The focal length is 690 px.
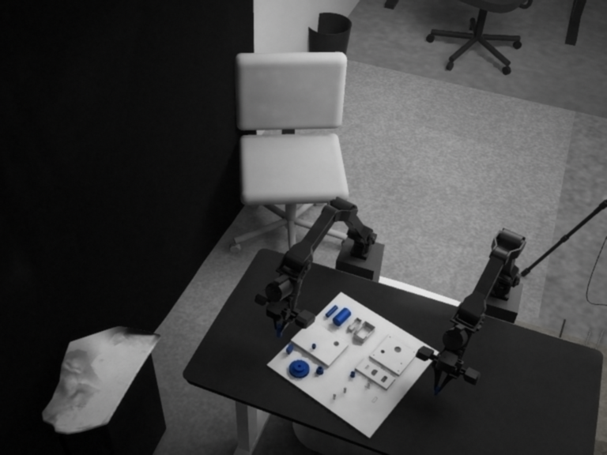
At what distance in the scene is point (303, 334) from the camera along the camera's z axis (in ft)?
7.184

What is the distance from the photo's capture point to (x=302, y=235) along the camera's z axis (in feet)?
12.386

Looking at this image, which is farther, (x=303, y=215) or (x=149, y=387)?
(x=303, y=215)

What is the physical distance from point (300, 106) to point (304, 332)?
1528mm

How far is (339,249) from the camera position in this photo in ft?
12.176

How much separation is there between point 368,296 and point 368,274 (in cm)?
12.7

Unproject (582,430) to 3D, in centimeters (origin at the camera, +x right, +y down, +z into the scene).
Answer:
(80.7, 58.6, 200.1)

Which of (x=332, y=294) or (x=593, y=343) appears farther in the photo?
(x=593, y=343)

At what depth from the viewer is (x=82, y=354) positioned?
8.021ft

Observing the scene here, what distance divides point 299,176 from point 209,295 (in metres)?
0.750

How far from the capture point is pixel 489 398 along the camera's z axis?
6.781 ft

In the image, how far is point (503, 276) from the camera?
7.329 feet

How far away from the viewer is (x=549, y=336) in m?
2.239

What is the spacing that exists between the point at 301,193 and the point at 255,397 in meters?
1.373

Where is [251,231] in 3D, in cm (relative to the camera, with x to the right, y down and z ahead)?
(-27.1, 1.9, 362.9)

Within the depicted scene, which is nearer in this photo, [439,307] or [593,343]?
[439,307]

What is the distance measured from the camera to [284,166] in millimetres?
3370
